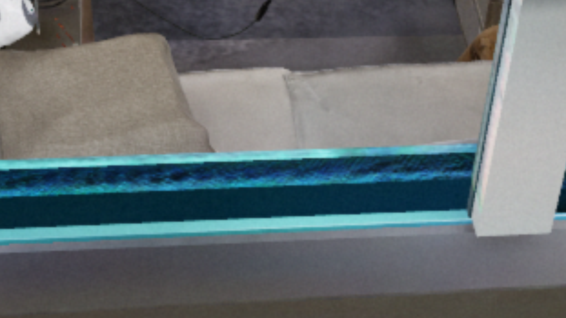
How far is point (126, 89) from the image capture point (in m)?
3.983

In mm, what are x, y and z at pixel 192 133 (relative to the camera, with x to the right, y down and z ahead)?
(-212, -60, 3907)

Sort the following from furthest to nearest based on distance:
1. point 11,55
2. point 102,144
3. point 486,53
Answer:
point 486,53, point 11,55, point 102,144

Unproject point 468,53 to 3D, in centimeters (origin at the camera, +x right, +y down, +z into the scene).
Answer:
(51.3, -29.2, 457.2)

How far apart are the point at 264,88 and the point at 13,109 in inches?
26.27

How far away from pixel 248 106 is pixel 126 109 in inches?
15.52

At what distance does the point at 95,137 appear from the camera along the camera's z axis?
386.1 centimetres

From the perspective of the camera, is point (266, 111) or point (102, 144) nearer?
point (102, 144)

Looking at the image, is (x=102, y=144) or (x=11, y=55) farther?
(x=11, y=55)

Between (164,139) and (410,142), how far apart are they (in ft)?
2.139

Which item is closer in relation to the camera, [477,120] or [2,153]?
[2,153]

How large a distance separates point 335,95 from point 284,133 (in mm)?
188

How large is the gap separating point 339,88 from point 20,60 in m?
0.811

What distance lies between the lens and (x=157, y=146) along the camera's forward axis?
389.1cm

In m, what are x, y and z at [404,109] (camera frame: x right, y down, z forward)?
(0.311, -0.126, 4.235)

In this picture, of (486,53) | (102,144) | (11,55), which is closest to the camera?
(102,144)

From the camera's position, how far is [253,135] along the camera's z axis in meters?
4.142

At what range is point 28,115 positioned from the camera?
3949 mm

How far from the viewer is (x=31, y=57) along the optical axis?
4.068 meters

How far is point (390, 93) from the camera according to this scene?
427.3 centimetres

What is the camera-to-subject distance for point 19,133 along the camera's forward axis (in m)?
3.903

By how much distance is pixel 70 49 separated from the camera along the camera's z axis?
4.071 metres

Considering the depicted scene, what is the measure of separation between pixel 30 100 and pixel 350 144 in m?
0.789
